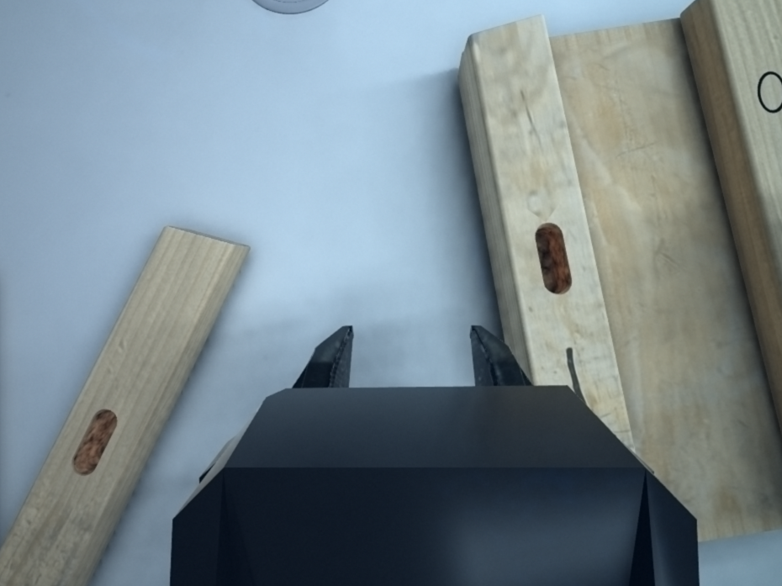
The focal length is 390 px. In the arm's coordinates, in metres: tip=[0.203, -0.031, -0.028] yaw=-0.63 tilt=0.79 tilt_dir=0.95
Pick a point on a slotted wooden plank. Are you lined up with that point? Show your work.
Slotted wooden plank: at (165, 348)
Spot straight below the gripper: (411, 329)
Error right in the image ≈ -0.112 m
Error up in the image ≈ -0.008 m
Image right, in the arm's axes = (cos(yaw), sin(yaw)) = (cos(-0.63), sin(-0.63)) = (0.808, -0.589)
Image up, in the arm's axes = (-sin(yaw), cos(yaw)) = (0.589, 0.808)
Move = error right × image right + error up × image up = -0.112 × (0.808, -0.589) + (-0.008) × (0.589, 0.808) = (-0.095, 0.060) m
Goal = tip + move = (0.203, -0.031) + (-0.095, 0.060) = (0.108, 0.029) m
Length of the move = √((-0.095)² + 0.060²) = 0.112 m
Lined up (within 0.02 m)? 0.112 ≥ 0.02, so no
